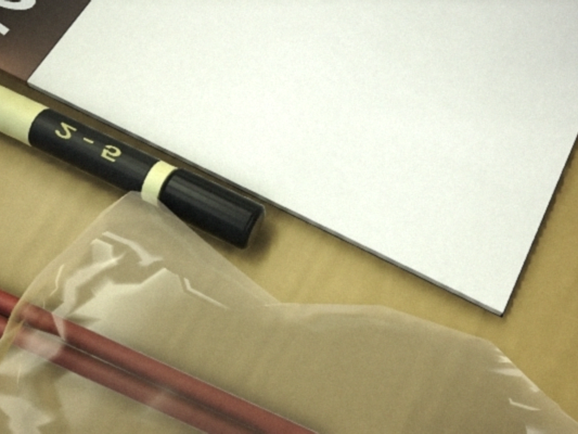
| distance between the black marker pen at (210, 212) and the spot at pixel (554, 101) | 15.0 cm. |
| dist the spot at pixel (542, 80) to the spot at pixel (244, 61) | 12.5 cm. |
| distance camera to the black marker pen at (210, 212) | 26.1 cm. |
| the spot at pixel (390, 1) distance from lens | 31.3 cm. |
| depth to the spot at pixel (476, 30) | 30.7 cm. |
